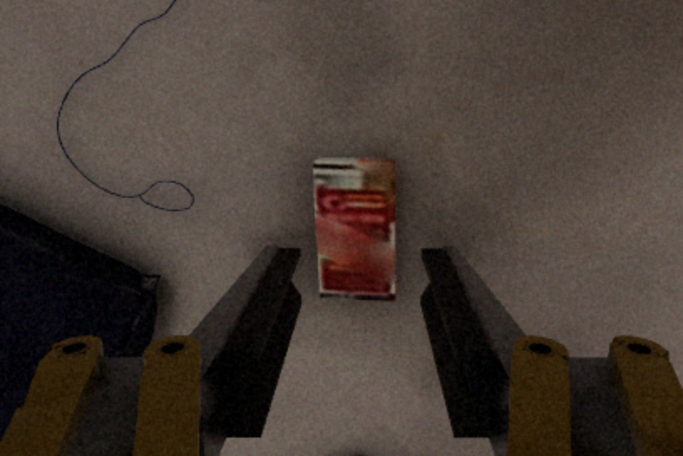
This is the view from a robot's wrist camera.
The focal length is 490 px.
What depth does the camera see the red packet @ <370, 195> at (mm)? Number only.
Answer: 169
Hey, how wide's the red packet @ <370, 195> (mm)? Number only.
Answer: 28
